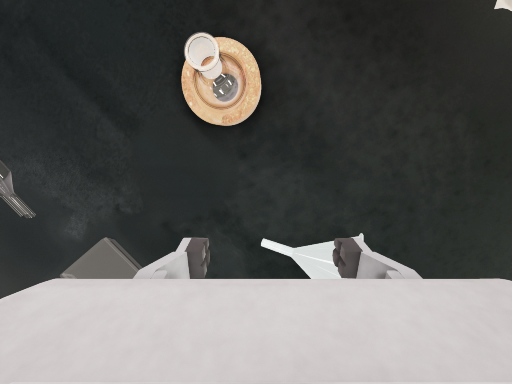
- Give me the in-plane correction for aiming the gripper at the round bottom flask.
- 0.04 m left and 0.11 m up
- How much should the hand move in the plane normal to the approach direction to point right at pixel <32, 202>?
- 0.30 m left and 0.03 m down
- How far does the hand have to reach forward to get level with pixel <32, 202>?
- 0.15 m
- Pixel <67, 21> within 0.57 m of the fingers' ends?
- Yes
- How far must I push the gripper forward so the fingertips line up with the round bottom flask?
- 0.07 m
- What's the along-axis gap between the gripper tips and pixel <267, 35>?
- 0.15 m
